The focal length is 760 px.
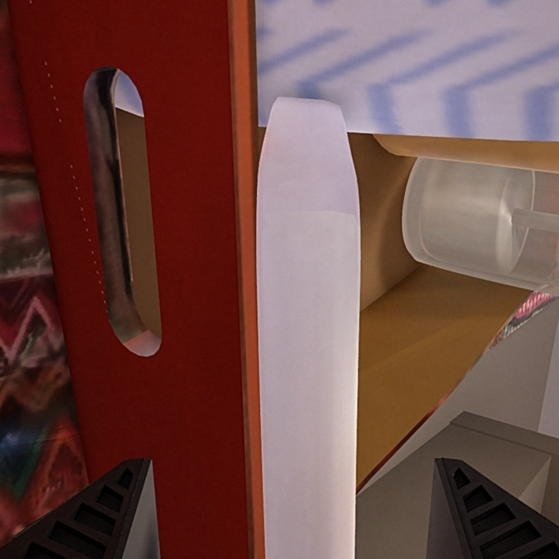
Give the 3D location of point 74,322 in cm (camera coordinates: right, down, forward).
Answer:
(-5.6, 1.2, 21.0)

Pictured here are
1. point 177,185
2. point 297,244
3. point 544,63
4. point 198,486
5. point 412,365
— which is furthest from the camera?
point 412,365

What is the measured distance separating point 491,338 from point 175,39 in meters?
0.25

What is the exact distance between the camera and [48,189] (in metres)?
0.20

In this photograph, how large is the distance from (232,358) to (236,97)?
0.06 m

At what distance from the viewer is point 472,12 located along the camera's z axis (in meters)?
0.15

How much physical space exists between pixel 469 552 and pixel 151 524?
0.05 m

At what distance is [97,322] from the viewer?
20.1 centimetres

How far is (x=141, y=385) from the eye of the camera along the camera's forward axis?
0.20 meters

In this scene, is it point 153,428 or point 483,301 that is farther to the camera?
point 483,301

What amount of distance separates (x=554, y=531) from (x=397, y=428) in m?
0.18

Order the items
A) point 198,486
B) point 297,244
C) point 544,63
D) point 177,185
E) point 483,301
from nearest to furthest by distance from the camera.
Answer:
point 297,244
point 544,63
point 177,185
point 198,486
point 483,301

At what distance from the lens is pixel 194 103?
0.515 feet

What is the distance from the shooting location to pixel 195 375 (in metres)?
0.18

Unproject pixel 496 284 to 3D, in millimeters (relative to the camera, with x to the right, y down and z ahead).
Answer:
(120, 3, 416)

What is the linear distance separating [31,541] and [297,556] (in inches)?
2.04

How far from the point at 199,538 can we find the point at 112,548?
10.6 cm

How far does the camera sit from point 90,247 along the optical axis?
7.51 inches

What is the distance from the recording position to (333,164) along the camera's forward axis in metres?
0.12

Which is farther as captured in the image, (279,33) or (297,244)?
(279,33)

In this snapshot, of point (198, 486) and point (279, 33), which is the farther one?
point (198, 486)

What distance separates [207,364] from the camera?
0.18 metres

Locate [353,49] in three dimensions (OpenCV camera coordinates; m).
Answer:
(0.016, -0.049, 0.160)
